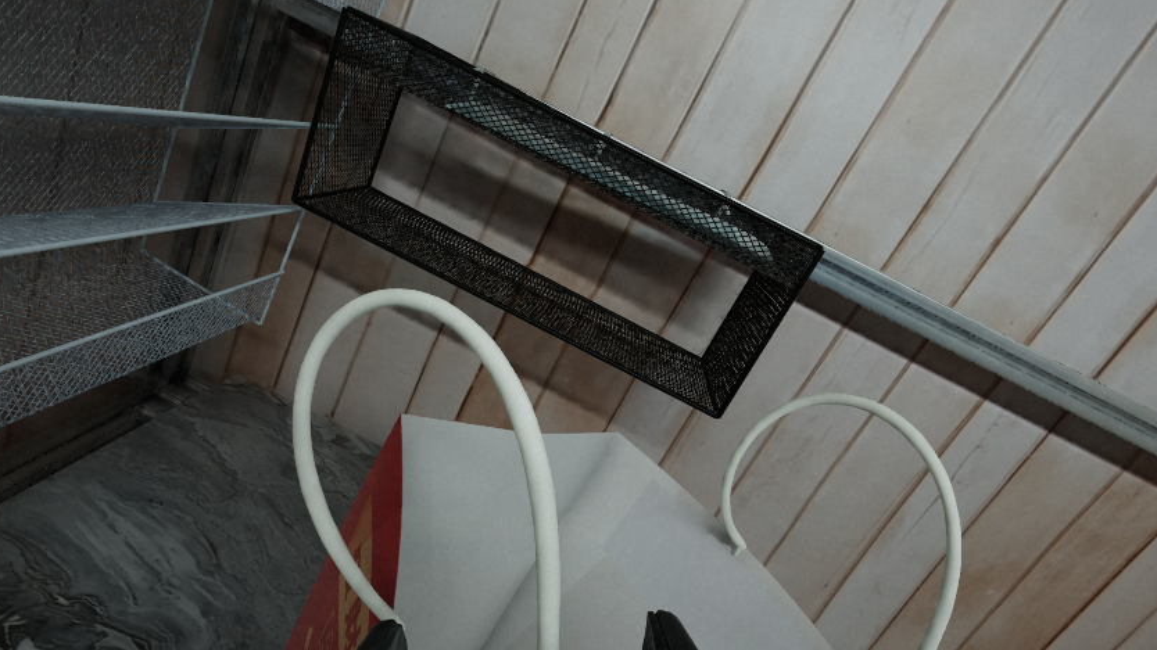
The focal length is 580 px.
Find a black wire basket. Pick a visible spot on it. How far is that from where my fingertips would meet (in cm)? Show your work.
Where the fingertips would meet: at (523, 643), depth ≈ 9.2 cm
Black wire basket: at (752, 287), depth ≈ 45.2 cm
Ahead = object depth − fingertip depth = 45.2 − 9.2 = 36.0 cm
Right of the fingertips ≈ 15.8 cm
Down from the fingertips ≈ -7.5 cm
Total distance = √(ahead² + right² + down²) = √(36.0² + 15.8² + (-7.5)²) = 40.0 cm
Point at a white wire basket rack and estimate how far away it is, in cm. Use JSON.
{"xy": [74, 226], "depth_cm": 31.2}
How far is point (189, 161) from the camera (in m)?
0.50
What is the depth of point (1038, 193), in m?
0.47
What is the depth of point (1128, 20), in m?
0.44
